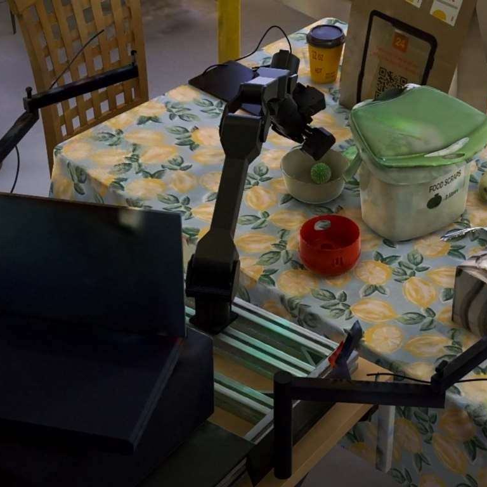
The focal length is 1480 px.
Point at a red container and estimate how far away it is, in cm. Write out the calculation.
Location: (340, 241)
Opposite edges: (299, 245), (360, 245)
Apparent span = 360 - 299 = 61 px
Physical span: about 11.9 cm
Depth = focal length * physical span / apparent span = 1480 * 11.9 / 61 = 288.7 cm
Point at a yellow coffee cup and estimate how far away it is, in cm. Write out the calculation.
Location: (326, 64)
Opposite edges: (326, 24), (326, 84)
Apparent span = 84 - 24 = 60 px
Physical span: about 14.1 cm
Depth = focal length * physical span / apparent span = 1480 * 14.1 / 60 = 347.8 cm
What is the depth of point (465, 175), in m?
3.024
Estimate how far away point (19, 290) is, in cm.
229.7
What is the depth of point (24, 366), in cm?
222.3
